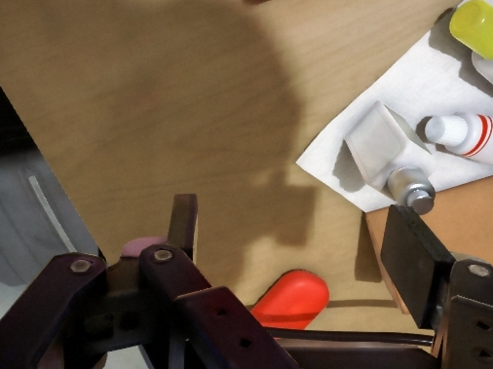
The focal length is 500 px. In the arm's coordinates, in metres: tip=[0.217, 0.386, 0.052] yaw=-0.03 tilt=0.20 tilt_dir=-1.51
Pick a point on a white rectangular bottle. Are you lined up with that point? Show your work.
White rectangular bottle: pixel (388, 136)
Spot straight below the gripper: (256, 75)
Offset right in the picture: about 0.068 m
Offset up in the picture: about -0.015 m
Picture right, in the arm's axes = (cos(yaw), sin(yaw)) = (cos(-0.03), sin(-0.03)) = (1.000, -0.030)
Picture up, in the arm's axes = (-sin(yaw), cos(yaw)) = (0.030, 1.000)
Move = offset right * picture right + offset up * picture up = 0.068 * (1.000, -0.030) + (-0.015) * (0.030, 1.000) = (0.068, -0.017) m
Target = tip + move = (0.217, 0.386) + (0.068, -0.017) = (0.285, 0.369) m
Distance to move = sqrt(0.068^2 + (-0.017)^2) = 0.070 m
Lined up (within 0.02 m)? 0.070 >= 0.02, so no
